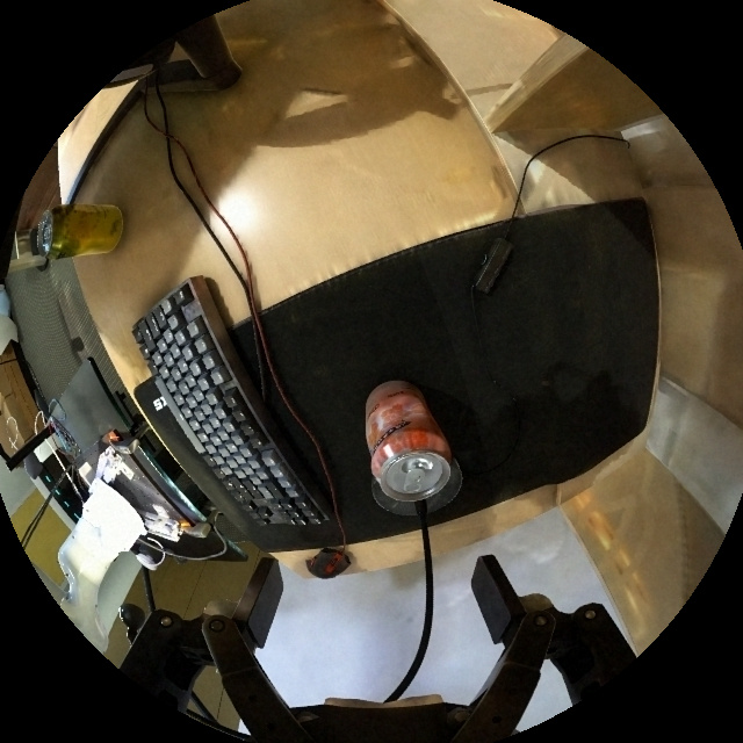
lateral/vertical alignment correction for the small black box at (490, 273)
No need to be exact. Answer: 11 cm right, then 17 cm up
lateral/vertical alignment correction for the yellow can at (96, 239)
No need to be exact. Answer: 33 cm left, then 24 cm up
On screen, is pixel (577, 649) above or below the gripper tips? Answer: below
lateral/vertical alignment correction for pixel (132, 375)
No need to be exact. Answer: 36 cm left, then 7 cm up
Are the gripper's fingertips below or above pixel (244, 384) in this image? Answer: below
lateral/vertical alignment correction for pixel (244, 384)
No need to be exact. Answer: 14 cm left, then 6 cm up
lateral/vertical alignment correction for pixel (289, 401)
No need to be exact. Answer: 10 cm left, then 4 cm up
